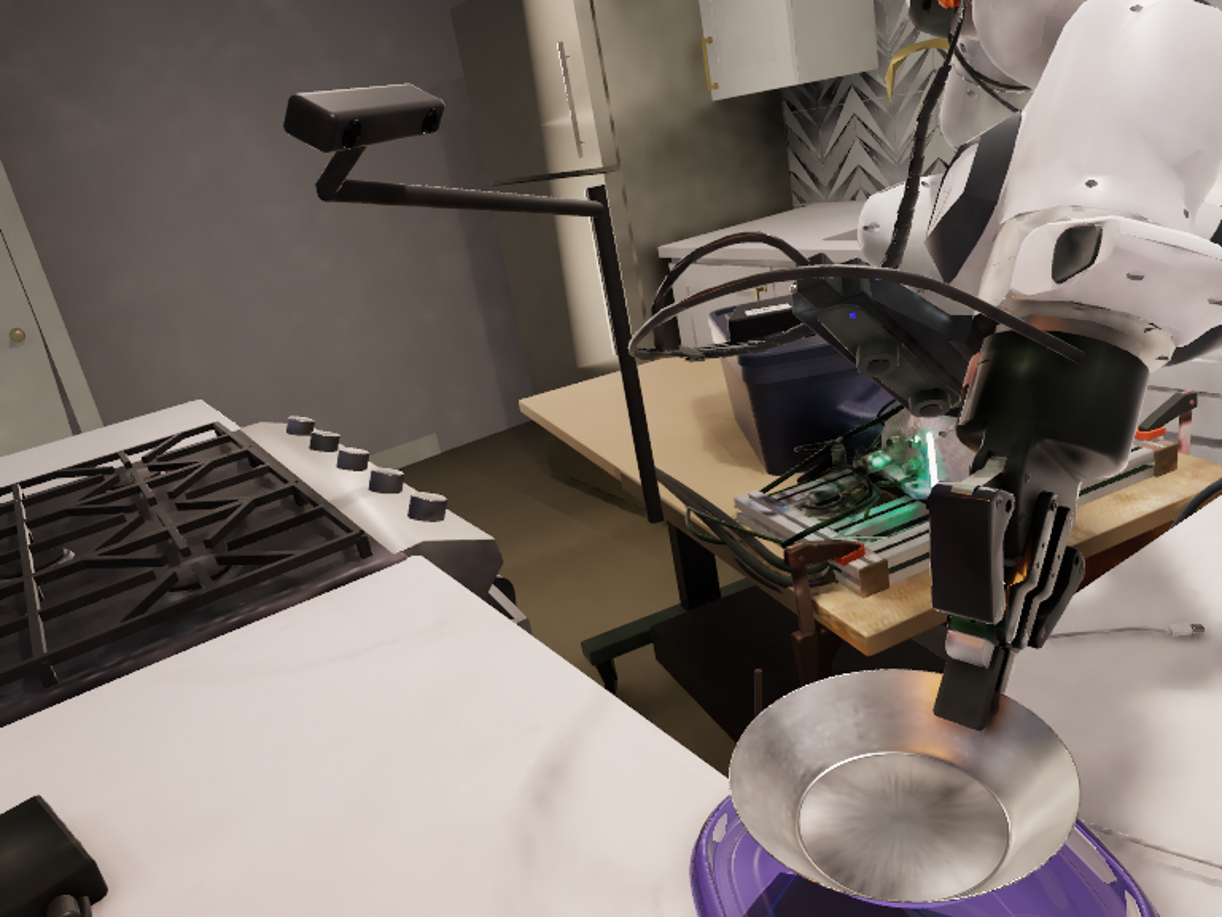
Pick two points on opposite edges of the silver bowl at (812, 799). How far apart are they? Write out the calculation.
Physical span ≈ 13.3 cm
Edge pixels: (728, 788), (1080, 788)
Apparent span = 1080 − 728 = 352 px
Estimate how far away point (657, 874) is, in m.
0.48
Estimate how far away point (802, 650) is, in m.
1.08
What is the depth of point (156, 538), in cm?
102.9
